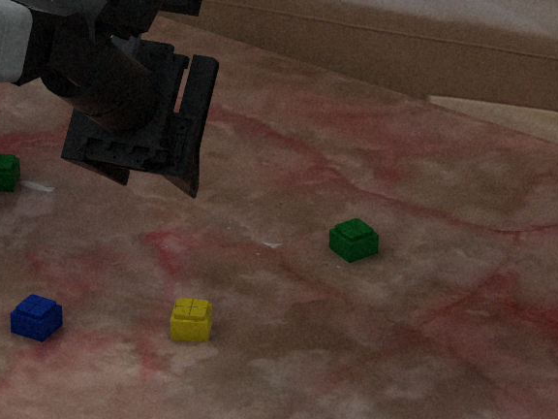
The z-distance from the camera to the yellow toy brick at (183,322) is 7.1 ft.
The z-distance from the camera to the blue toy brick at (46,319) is 7.2 ft.
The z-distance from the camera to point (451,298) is 7.4 ft.
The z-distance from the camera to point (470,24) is 8.1 ft.
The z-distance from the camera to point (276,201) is 7.9 ft.
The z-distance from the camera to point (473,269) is 7.5 ft.
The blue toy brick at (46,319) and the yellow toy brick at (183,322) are 0.4 ft apart.
